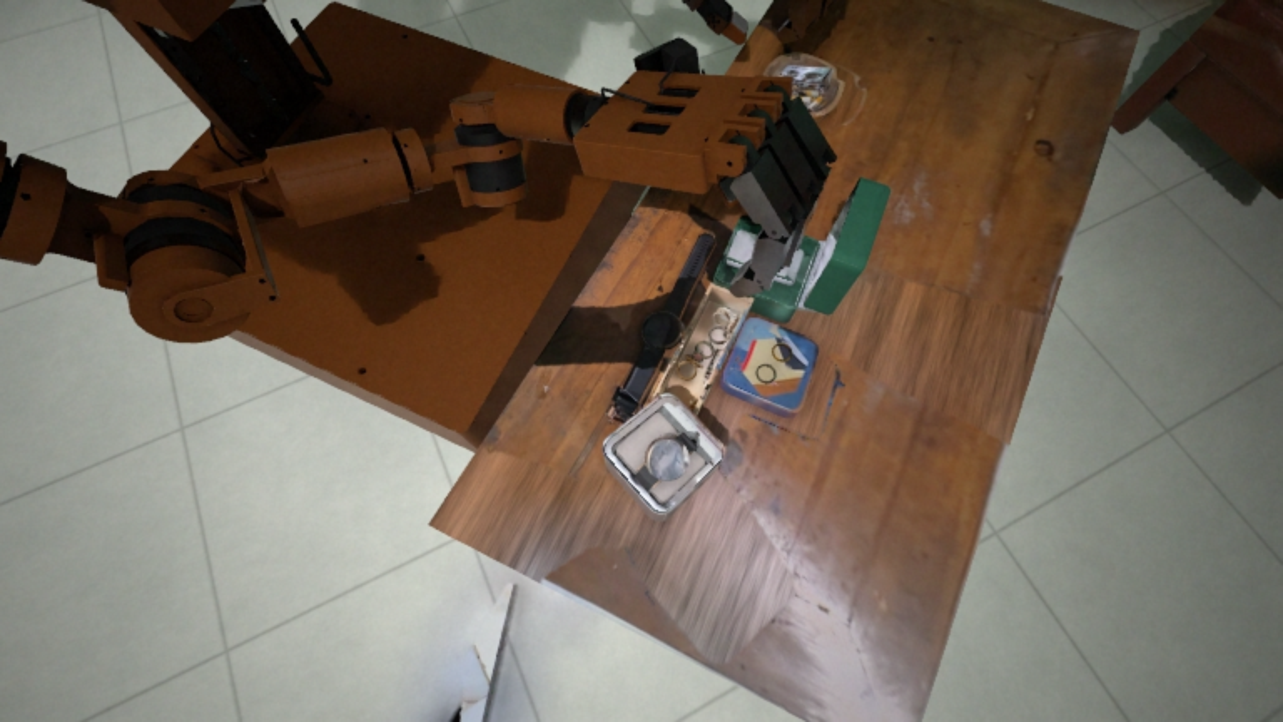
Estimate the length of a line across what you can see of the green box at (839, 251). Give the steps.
Real size ≈ 16.7 cm
Edges: (775, 320), (887, 202)
Size in pixels = sqrt((887 - 775)^2 + (320 - 202)^2) = 163 px
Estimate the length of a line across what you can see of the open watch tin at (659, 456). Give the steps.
Real size ≈ 9.6 cm
Edges: (625, 489), (699, 419)
Size in pixels = sqrt((699 - 625)^2 + (489 - 419)^2) = 102 px
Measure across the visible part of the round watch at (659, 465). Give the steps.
Real size ≈ 6.4 cm
Edges: (640, 484), (688, 437)
Size in pixels = sqrt((688 - 640)^2 + (484 - 437)^2) = 67 px
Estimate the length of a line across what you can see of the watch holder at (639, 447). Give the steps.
Real size ≈ 5.8 cm
Edges: (623, 462), (668, 421)
Size in pixels = sqrt((668 - 623)^2 + (462 - 421)^2) = 61 px
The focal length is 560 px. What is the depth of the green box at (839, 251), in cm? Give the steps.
Distance from the camera = focal length * real size / size in pixels = 560 * 16.7 / 163 = 57.4 cm
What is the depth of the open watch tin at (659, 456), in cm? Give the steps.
Distance from the camera = focal length * real size / size in pixels = 560 * 9.6 / 102 = 52.7 cm
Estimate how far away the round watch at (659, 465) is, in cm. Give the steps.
Distance from the camera = focal length * real size / size in pixels = 560 * 6.4 / 67 = 53.5 cm
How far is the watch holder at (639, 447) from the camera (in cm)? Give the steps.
Distance from the camera = focal length * real size / size in pixels = 560 * 5.8 / 61 = 53.2 cm
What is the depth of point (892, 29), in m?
0.829
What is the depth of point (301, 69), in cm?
79.4
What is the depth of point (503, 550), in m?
0.550
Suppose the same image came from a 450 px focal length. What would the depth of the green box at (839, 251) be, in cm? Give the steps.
Distance from the camera = focal length * real size / size in pixels = 450 * 16.7 / 163 = 46.1 cm
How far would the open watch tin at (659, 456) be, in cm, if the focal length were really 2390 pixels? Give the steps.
Distance from the camera = focal length * real size / size in pixels = 2390 * 9.6 / 102 = 224.9 cm
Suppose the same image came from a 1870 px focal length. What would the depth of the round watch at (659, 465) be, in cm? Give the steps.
Distance from the camera = focal length * real size / size in pixels = 1870 * 6.4 / 67 = 178.6 cm
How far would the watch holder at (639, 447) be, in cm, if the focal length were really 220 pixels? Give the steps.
Distance from the camera = focal length * real size / size in pixels = 220 * 5.8 / 61 = 20.9 cm
